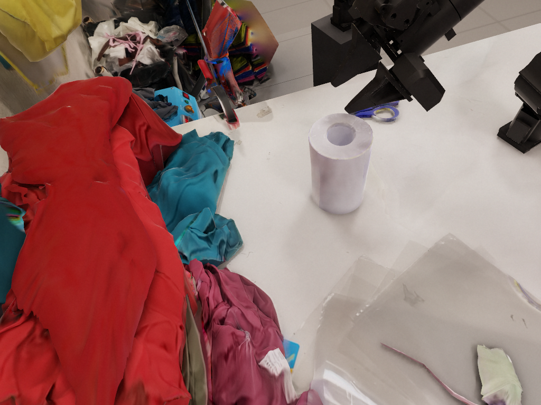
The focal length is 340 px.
Prompt: Determine whether the surface at column 243, row 56 or the red garment at pixel column 84, row 273 is closer to the camera. Format: JSON
Response: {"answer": "red garment at pixel column 84, row 273"}

Prompt: camera to the large white label roll at pixel column 343, row 165 distance pls
(Unit: m) Format: JSON
Response: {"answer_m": 0.475}

Prompt: Which is at less depth: the surface at column 191, row 21 or the surface at column 17, row 287? Format: JSON
Response: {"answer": "surface at column 17, row 287"}

Prompt: When you look at this photo, can you tell me which of the two, the surface at column 106, row 222 or the surface at column 338, row 6, is positioned farther away from the camera that took it? Format: JSON
Response: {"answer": "surface at column 338, row 6"}

Prompt: Calculate the distance from the large white label roll at pixel column 343, row 165 to the red garment at pixel column 84, row 273. (Unit: m) Format: JSON
Response: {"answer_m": 0.351}

Prompt: camera to the surface at column 78, row 15 distance pls
(Unit: m) Format: JSON
Response: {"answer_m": 0.927}

Prompt: how far away is the surface at column 201, row 15 from the camera in this shot
(Unit: m) Format: JSON
Response: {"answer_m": 1.850}

Prompt: If I drew a straight line from the surface at column 191, row 21 to the surface at column 338, row 6, how long would it be, in m? Format: JSON
Response: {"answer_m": 1.216}

